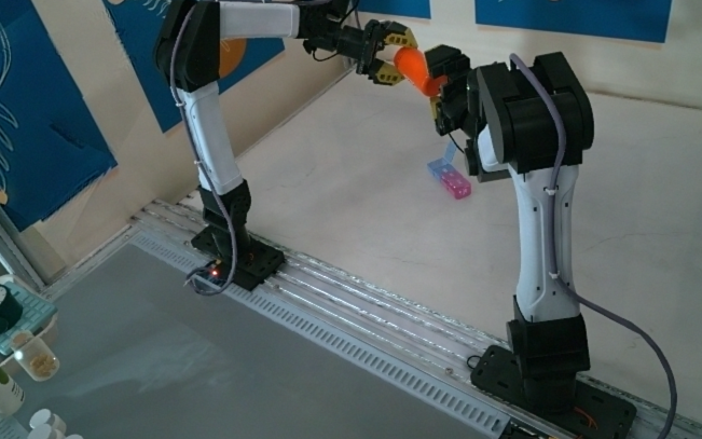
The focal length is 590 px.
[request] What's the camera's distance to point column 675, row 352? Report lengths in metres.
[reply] approximately 0.820 m
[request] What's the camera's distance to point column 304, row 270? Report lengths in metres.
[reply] approximately 1.081 m
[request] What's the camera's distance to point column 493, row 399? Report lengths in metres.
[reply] approximately 0.814 m
